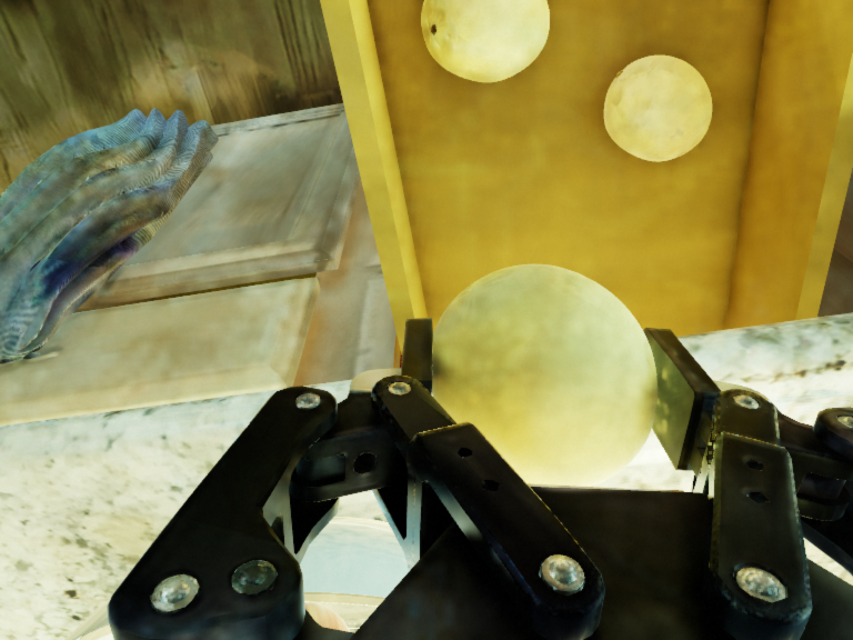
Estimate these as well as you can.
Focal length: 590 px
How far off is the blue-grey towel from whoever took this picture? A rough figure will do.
52 cm
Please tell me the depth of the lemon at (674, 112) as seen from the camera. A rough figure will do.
33 cm
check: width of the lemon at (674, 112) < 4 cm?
no
